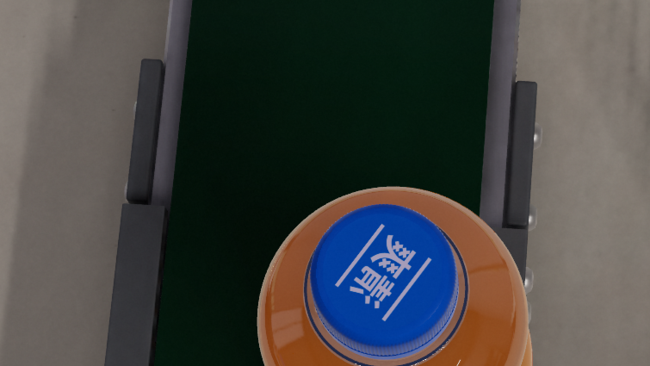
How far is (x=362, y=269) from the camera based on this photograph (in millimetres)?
427

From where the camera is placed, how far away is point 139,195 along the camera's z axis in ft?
1.970

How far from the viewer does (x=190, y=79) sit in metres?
0.604

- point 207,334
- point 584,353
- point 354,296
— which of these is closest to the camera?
point 354,296

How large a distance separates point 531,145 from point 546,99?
7.5 cm

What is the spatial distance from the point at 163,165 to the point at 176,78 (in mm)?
25

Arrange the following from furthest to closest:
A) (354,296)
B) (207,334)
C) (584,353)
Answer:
1. (584,353)
2. (207,334)
3. (354,296)

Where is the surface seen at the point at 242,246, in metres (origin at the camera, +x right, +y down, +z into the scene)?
(-0.022, 0.017, 0.591)

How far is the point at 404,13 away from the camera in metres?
0.605

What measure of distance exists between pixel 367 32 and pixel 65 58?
0.398ft

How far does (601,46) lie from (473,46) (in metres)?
0.084

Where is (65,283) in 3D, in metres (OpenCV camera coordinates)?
(-0.078, 0.030, 0.665)

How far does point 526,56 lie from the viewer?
673 millimetres

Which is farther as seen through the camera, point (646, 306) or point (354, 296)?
point (646, 306)

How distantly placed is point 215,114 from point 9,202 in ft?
0.329

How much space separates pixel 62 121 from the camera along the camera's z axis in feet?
2.225

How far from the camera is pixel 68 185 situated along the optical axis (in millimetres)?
673

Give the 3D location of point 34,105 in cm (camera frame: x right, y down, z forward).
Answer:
(-8.9, -2.4, 68.0)

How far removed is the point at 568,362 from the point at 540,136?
7.9 centimetres

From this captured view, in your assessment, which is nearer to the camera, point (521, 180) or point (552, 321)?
point (521, 180)

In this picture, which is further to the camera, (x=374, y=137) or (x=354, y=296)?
(x=374, y=137)

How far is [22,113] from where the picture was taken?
68.0cm

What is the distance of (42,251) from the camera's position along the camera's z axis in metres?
0.668
